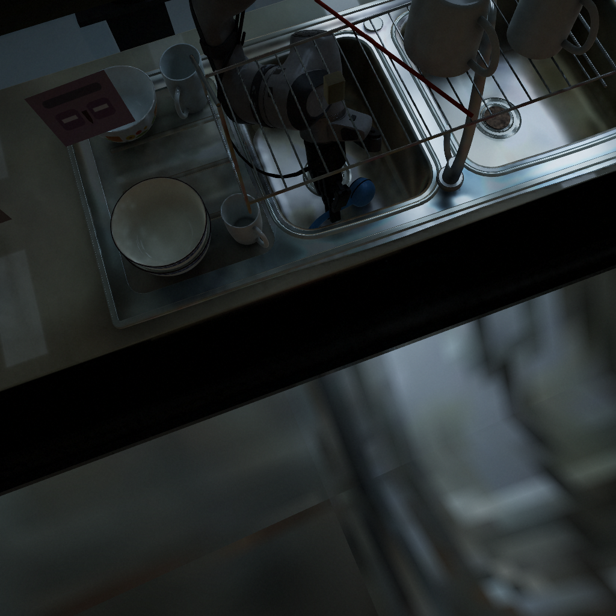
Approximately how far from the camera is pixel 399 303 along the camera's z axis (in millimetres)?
1403

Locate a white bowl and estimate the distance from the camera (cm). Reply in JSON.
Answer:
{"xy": [160, 216], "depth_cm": 97.1}

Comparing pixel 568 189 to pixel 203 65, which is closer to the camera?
pixel 568 189

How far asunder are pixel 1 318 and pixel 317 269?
1.791ft

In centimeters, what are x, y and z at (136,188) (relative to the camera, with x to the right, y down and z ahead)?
(-27.8, -19.4, 92.5)

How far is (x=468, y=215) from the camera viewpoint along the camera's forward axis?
100.2cm

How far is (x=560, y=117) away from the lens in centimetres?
125.5

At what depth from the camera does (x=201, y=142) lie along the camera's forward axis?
3.512 feet

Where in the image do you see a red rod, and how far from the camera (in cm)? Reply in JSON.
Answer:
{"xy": [465, 110], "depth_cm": 69.6}

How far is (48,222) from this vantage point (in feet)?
3.37

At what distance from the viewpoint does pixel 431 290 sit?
139.6cm

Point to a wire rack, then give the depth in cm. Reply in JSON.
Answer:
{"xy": [240, 178], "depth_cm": 62.2}

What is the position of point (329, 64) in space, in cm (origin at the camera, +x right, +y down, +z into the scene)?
(3.6, -40.0, 93.7)

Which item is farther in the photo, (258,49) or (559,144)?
(559,144)

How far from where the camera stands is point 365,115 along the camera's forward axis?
3.388 feet

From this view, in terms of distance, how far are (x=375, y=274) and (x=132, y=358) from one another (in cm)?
50.0

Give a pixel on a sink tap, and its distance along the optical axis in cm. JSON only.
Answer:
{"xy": [448, 173], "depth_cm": 98.5}

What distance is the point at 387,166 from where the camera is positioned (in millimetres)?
1217

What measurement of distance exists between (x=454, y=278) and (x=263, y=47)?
671mm

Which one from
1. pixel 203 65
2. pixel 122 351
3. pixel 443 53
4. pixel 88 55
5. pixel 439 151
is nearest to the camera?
pixel 443 53

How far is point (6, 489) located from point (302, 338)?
100.0 cm
